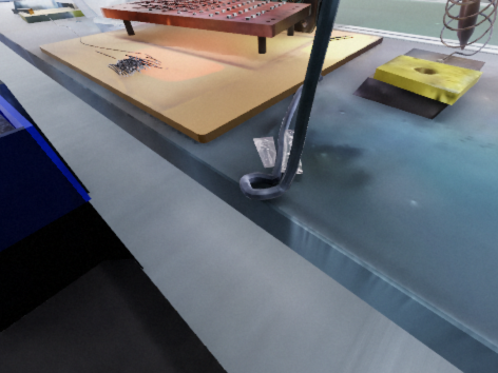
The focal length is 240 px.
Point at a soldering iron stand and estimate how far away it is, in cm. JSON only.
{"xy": [413, 101], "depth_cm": 22.3}
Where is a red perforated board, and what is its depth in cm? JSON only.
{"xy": [178, 11], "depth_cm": 35.4}
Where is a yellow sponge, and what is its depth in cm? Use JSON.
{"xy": [438, 85], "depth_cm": 20.4}
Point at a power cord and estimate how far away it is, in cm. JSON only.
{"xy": [298, 145], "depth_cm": 12.9}
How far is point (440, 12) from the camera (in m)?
0.577
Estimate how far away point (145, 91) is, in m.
0.257
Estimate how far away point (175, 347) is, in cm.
54.6
